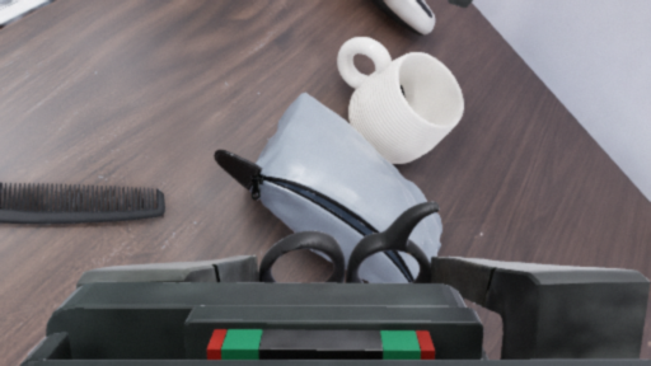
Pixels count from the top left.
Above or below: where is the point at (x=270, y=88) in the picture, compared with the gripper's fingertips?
above

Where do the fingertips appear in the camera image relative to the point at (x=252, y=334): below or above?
above

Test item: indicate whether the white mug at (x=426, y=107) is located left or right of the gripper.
right

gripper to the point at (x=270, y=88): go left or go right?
left

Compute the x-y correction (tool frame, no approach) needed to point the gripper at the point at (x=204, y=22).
4.5 inches left, then 3.3 inches up

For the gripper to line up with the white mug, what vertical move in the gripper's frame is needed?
0.1 inches up

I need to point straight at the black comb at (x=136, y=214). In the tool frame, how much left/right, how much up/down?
5.5 inches left, then 1.9 inches down

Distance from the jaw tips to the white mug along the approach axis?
15.2 inches

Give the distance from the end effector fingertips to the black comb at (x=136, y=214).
10.1 inches

